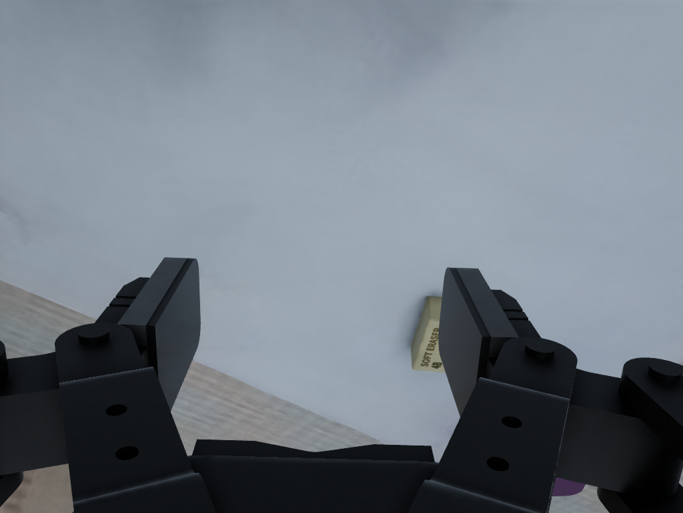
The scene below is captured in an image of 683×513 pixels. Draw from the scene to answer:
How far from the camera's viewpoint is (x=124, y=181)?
0.836 feet

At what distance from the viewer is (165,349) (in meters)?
0.123

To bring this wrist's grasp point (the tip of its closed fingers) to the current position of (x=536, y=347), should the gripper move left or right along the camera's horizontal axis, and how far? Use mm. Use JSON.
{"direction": "right", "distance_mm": 37}

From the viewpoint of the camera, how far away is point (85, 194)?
0.260m

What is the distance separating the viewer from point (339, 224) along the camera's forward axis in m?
0.269

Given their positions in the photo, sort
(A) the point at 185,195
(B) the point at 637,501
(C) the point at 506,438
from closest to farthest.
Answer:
(C) the point at 506,438, (B) the point at 637,501, (A) the point at 185,195

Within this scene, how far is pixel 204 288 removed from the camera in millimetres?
303

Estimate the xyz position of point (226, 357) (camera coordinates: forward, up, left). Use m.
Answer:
(0.346, -0.052, 0.060)

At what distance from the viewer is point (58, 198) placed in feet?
0.861

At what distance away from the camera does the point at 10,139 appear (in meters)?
0.241

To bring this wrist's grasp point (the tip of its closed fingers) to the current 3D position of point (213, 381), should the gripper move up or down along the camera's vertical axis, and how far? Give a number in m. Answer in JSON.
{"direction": "down", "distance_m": 0.058}

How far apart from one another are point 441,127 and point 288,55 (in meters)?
0.059

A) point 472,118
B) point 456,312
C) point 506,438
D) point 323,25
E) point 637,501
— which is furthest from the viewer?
point 472,118

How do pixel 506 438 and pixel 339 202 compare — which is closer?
pixel 506 438

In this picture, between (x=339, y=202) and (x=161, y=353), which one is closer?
(x=161, y=353)

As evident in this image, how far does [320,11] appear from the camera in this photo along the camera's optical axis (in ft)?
0.659

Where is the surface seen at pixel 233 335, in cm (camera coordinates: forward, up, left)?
(33.1, -3.9, 5.4)

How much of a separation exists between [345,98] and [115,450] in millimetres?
170

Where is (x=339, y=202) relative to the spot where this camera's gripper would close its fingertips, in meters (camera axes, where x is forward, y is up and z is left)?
(0.108, 0.032, -0.004)

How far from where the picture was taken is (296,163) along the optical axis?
246mm

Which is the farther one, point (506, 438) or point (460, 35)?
point (460, 35)

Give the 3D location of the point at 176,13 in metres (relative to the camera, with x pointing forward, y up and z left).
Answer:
(0.203, 0.074, 0.050)

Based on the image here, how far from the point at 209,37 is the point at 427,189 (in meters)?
0.097

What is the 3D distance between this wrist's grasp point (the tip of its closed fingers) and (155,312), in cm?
4.3

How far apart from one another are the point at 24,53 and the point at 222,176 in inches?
3.02

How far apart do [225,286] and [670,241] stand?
19.0 cm

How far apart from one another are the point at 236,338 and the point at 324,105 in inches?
5.84
